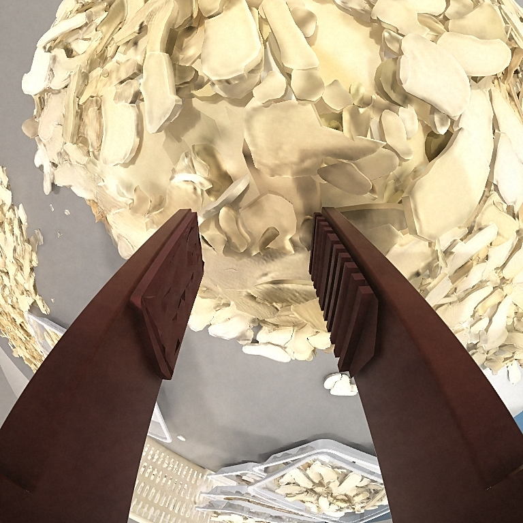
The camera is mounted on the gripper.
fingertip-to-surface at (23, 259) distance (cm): 39.1
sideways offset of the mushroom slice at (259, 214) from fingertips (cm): right by 0.1
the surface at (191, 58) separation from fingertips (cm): 6.6
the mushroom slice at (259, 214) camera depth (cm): 8.1
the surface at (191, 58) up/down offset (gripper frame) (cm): up by 6.0
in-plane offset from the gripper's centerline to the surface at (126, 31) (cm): left by 5.6, up by 8.6
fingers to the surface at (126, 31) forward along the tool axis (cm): 3.6
